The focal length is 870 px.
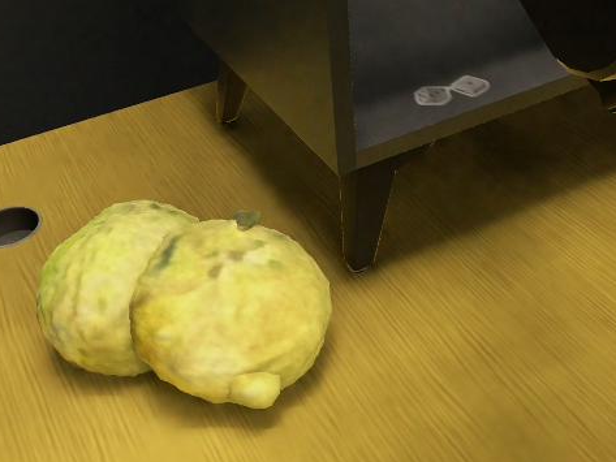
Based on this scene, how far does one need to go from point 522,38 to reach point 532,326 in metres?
0.242

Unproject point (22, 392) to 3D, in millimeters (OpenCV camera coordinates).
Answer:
(-211, 120, 638)

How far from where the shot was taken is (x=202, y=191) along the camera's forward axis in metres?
0.819

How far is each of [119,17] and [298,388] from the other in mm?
670

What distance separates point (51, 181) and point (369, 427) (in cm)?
43.6

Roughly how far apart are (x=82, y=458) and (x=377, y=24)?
0.438m

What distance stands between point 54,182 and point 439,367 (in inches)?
17.19

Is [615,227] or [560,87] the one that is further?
[615,227]

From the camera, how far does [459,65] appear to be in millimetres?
697

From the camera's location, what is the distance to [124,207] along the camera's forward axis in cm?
65.6

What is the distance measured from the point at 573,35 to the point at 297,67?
33.8 centimetres

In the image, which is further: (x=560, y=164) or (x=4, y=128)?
(x=4, y=128)

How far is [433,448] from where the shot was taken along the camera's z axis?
0.572 metres

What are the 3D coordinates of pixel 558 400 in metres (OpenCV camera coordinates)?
(0.172, 0.116, 0.595)

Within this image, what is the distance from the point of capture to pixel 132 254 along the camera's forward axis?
61.1 centimetres

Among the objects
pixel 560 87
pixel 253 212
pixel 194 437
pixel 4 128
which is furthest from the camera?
pixel 4 128

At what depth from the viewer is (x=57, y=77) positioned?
1.103 m

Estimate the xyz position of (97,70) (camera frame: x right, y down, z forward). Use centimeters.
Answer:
(-27.6, -20.9, 113.4)

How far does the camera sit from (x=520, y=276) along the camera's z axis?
2.279ft

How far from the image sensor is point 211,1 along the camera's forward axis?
739 mm

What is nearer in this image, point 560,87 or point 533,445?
point 533,445

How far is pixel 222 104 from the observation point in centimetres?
88.7

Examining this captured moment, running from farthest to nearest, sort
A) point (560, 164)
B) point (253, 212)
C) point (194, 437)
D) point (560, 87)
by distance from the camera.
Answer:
point (560, 164), point (560, 87), point (253, 212), point (194, 437)
